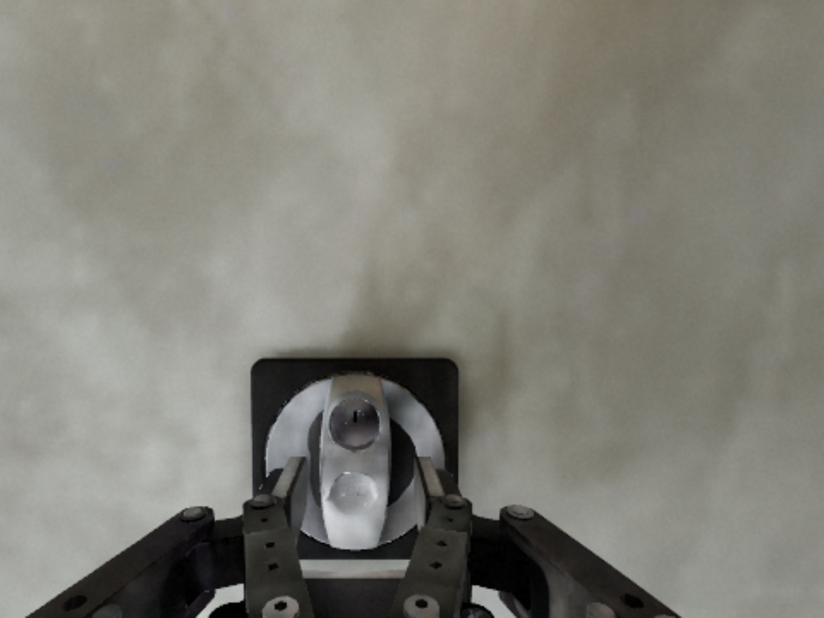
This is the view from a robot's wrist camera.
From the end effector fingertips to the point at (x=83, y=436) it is 12.0 cm.
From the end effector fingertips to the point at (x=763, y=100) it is 22.7 cm.
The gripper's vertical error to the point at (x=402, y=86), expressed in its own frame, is 15.8 cm up.
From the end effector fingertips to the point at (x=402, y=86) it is 16.0 cm.
